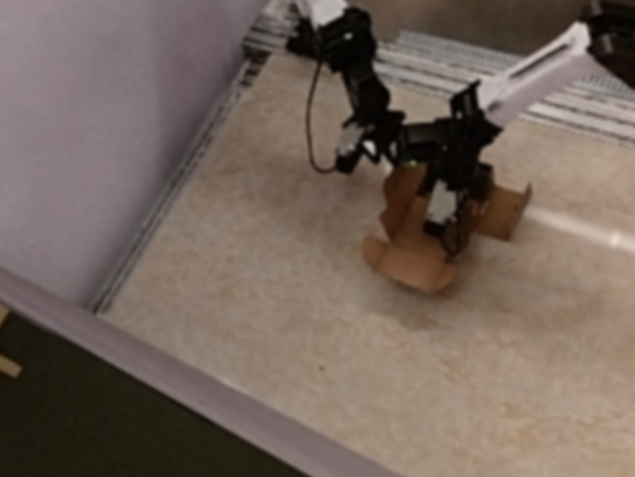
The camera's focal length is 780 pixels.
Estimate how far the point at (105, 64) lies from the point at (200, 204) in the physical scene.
Measured in 3D, the distance from the point at (200, 204) to the point at (105, 64) is 1.1 feet.

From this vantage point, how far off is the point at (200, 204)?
The distance from the camera to the point at (200, 204) is 5.2 feet.

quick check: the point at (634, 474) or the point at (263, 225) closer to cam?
Between the point at (634, 474) and the point at (263, 225), the one closer to the camera is the point at (634, 474).

